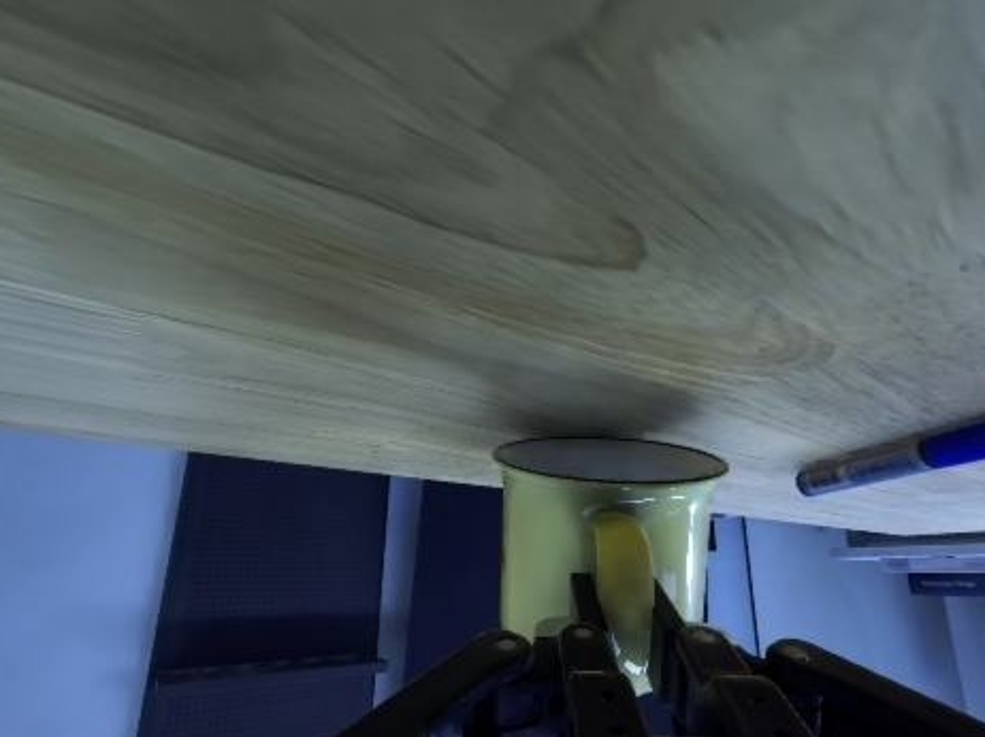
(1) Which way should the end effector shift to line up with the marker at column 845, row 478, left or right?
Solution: right
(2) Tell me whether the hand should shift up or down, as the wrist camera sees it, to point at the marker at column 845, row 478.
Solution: up
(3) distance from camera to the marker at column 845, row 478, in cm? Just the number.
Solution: 29.7
